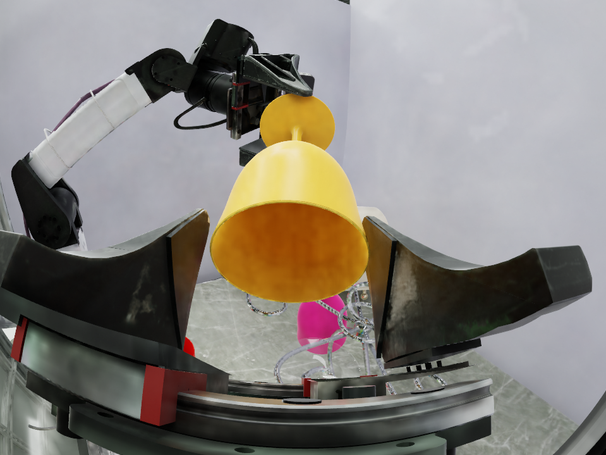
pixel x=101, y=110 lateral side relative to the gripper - left
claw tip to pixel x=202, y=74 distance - 11.3 inches
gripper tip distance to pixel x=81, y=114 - 11.7 inches
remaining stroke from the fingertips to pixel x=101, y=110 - 6.2 inches
